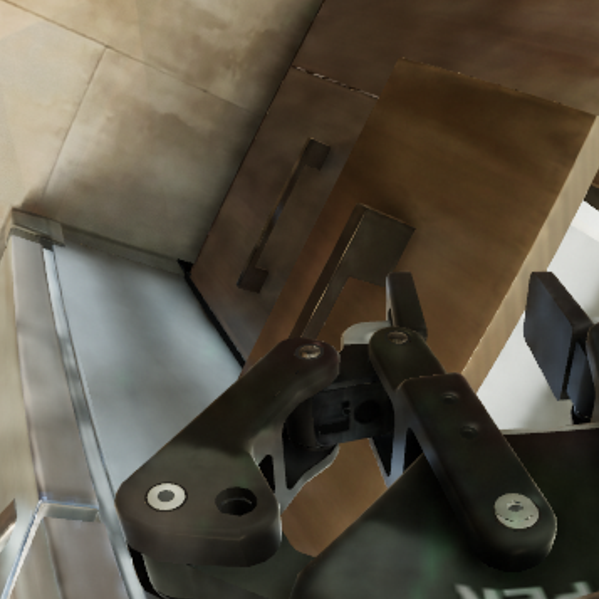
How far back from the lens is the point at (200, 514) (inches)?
I'd say 3.2 inches.

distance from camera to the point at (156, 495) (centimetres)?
Maybe 8.3 centimetres.

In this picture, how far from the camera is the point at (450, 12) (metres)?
Looks like 0.631 metres.

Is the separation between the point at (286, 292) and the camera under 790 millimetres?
yep

